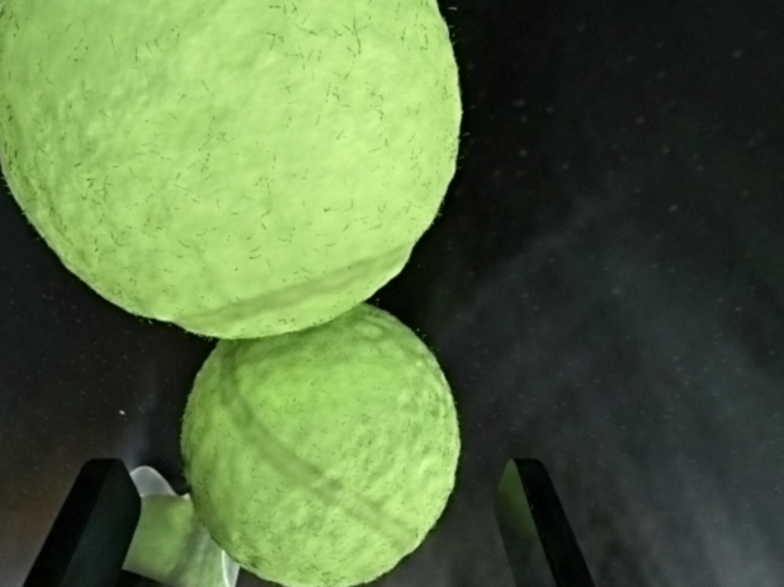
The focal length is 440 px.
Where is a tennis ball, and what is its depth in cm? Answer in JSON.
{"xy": [320, 411], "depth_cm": 8.2}
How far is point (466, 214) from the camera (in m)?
0.109
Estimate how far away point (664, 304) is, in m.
0.113
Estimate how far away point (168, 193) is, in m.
0.043
